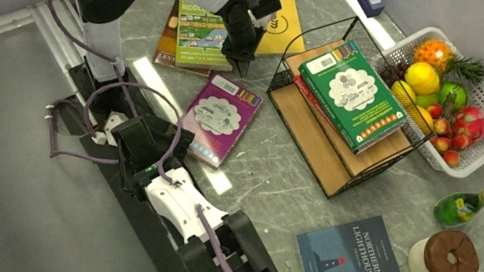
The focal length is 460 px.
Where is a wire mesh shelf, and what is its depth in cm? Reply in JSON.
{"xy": [334, 166], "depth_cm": 106.4}
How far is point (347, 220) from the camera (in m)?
1.034
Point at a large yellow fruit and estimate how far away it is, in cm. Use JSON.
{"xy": [431, 83], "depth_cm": 108.8}
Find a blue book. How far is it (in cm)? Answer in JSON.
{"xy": [329, 256], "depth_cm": 97.3}
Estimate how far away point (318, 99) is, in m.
0.899
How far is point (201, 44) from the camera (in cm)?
108.6
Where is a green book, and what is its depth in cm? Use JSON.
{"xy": [362, 113], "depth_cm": 89.4}
